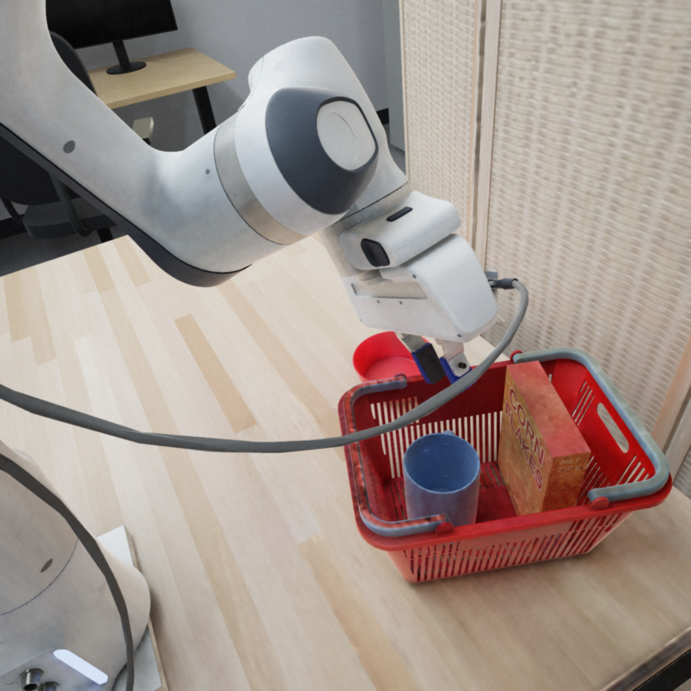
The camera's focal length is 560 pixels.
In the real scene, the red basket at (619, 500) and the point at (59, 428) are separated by 743 mm, point to point.
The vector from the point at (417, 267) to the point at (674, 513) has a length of 446 mm.
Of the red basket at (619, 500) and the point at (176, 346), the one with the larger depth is the point at (176, 346).
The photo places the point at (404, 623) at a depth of 557 mm.
